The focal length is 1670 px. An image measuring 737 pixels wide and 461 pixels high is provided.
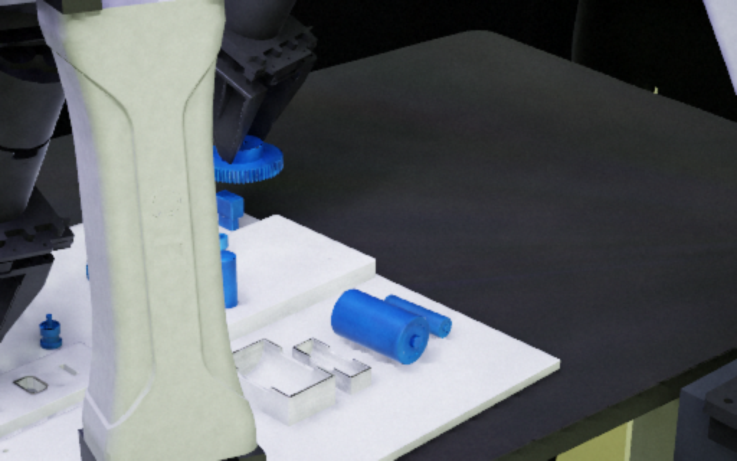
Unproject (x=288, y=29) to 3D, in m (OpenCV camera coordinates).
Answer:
(-0.058, -0.146, 1.211)

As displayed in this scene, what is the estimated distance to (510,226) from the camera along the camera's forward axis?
1.279 m

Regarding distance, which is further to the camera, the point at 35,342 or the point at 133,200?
the point at 35,342

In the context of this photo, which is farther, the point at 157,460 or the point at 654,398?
the point at 654,398

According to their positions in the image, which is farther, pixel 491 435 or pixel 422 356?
pixel 422 356

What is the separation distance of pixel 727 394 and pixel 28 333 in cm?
45.6

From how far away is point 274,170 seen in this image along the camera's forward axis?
4.067 feet

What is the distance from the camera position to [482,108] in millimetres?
1502

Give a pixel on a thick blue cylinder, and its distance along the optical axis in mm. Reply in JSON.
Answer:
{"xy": [376, 320], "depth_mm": 1070}

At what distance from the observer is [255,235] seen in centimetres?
121.5

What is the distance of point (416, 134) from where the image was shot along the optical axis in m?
1.445

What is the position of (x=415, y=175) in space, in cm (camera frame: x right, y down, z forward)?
(3.8, -4.5, 136.7)

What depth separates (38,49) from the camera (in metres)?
0.902

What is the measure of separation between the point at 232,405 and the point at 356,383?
355mm

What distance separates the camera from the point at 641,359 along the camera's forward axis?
3.601 feet

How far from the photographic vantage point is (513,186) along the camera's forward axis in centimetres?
134.8

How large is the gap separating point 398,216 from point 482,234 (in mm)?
71

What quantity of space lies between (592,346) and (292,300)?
0.204 metres
